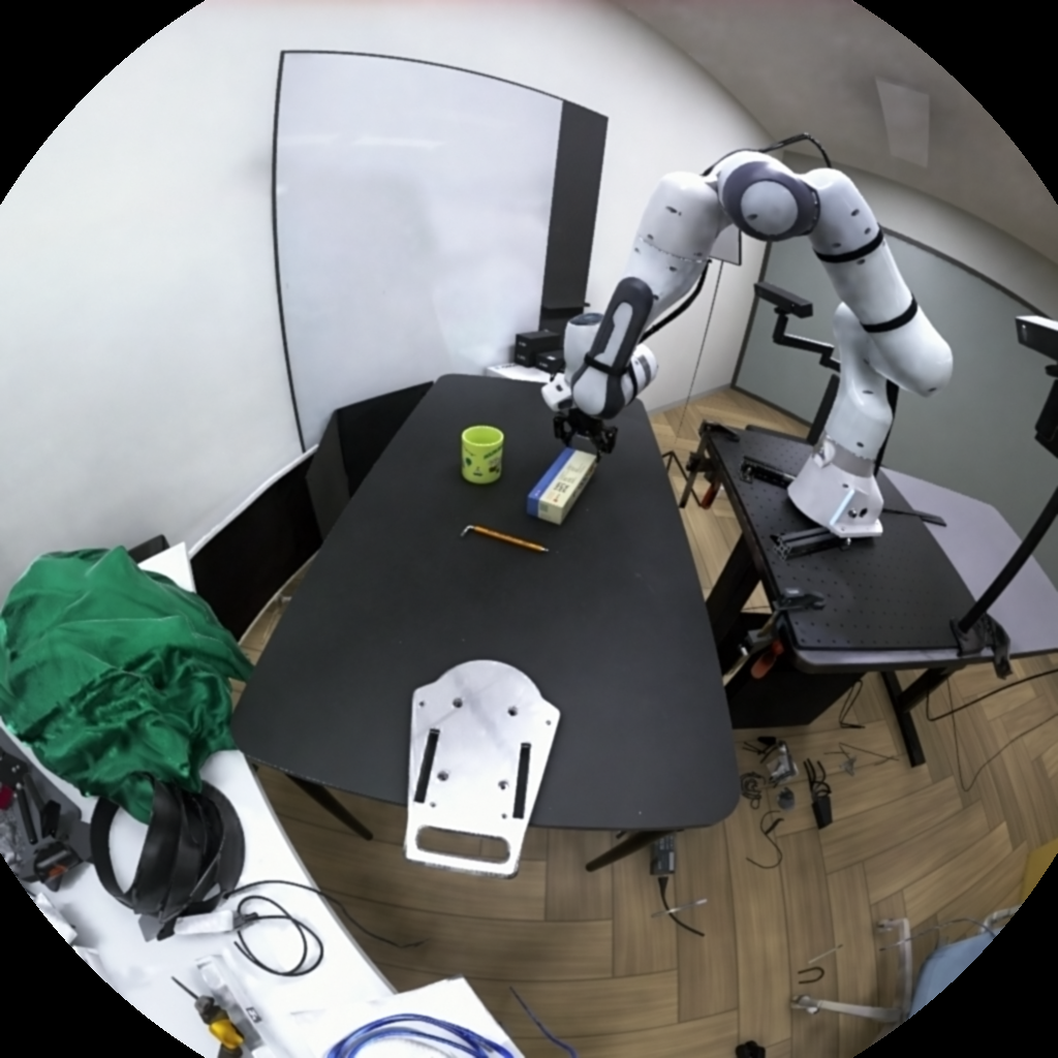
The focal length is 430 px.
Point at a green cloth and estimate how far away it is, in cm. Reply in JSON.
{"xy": [160, 653], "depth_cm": 40.2}
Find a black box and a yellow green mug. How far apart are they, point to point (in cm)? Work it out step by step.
Black box: pixel (546, 343), depth ~ 180.1 cm
Yellow green mug: pixel (474, 452), depth ~ 85.3 cm
Difference in the image plane ~ 70.4 cm
Depth difference = 180.1 - 85.3 = 94.8 cm
Distance = sqrt(difference in the image plane**2 + depth difference**2) = sqrt(70.4**2 + 94.8**2) = 118.1 cm
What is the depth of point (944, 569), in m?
0.618
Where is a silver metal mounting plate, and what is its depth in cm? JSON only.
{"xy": [496, 717], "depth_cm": 49.4}
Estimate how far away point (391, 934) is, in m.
0.706
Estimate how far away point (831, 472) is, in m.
0.596
